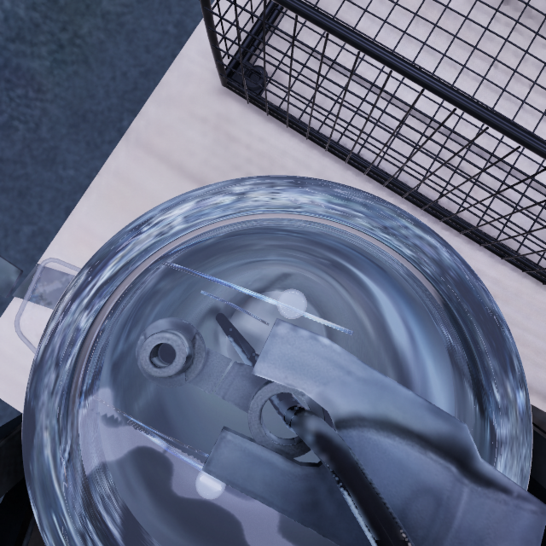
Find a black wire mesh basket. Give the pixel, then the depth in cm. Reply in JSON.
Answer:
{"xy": [257, 78], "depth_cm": 24.4}

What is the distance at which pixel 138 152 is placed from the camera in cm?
24.8

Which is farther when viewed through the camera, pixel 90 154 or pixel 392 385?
pixel 90 154

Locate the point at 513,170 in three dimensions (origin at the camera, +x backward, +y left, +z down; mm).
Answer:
(-246, -137, -59)

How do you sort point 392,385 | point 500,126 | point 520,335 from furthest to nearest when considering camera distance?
point 520,335 > point 500,126 > point 392,385

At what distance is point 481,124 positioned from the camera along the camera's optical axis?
24.8cm

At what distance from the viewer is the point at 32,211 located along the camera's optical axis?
2.833 ft

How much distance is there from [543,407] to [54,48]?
1033 millimetres

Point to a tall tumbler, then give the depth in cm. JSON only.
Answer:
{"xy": [351, 486], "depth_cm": 6.4}

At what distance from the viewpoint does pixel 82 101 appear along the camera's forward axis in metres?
0.878

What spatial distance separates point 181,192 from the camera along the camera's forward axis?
9.69 inches

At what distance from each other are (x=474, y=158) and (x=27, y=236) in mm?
861

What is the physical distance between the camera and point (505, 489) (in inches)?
2.65

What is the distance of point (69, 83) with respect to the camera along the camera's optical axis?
2.890ft

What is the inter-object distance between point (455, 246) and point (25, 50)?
991 millimetres

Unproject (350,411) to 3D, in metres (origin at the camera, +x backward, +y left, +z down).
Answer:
(-0.078, -0.014, 0.025)

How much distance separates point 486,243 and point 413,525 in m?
0.193

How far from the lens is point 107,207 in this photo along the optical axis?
246 mm

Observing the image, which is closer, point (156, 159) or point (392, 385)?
point (392, 385)
